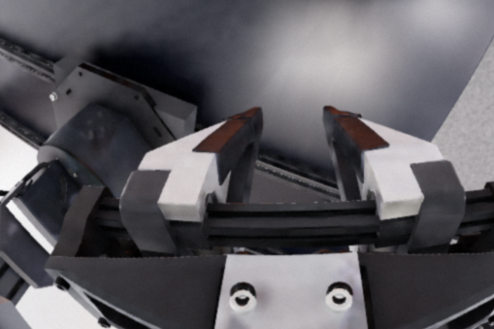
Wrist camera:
Q: Figure out whether the spot at pixel <273, 147> lies left or right of the hand.
A: left
Q: Tell me how far into the scene the spot at pixel <273, 147> sits, measured from the camera. Give it in mm.
A: 338
